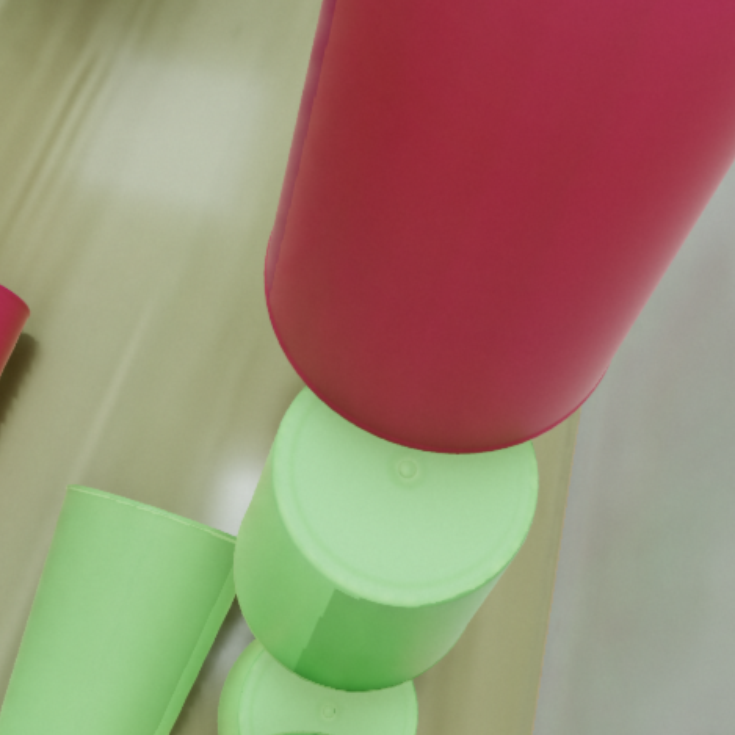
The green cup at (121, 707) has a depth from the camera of 22.3 cm.
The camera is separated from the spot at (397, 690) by 19.6 cm.
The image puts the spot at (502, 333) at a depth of 9.9 cm.
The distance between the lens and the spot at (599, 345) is 11.0 cm.
